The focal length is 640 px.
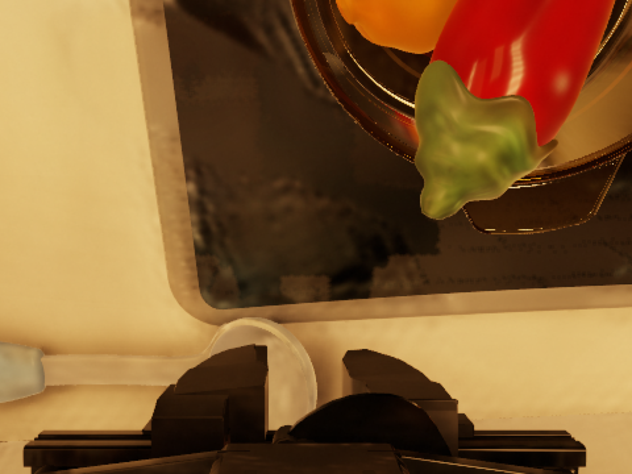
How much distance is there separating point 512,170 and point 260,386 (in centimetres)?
5.7

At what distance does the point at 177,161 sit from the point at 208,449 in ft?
0.258

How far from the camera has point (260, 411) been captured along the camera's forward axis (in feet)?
0.372

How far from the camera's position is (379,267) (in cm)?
17.1

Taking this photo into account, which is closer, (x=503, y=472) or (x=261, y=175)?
(x=503, y=472)

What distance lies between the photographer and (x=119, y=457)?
0.363ft

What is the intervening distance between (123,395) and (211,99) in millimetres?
92

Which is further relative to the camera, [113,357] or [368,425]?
[113,357]

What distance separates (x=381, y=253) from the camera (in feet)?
0.557

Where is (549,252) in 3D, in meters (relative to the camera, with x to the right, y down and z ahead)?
(0.062, 0.004, 0.171)

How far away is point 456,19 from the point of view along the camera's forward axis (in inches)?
4.19

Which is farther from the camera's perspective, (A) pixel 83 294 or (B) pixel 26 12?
(A) pixel 83 294

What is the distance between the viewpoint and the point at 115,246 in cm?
17.2

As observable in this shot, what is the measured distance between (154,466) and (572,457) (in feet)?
0.234

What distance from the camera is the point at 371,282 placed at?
0.172m

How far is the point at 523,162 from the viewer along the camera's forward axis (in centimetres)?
10.4

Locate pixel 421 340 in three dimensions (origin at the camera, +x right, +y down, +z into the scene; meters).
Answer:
(0.030, 0.030, 0.183)

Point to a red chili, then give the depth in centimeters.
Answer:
(485, 99), 10.0 centimeters
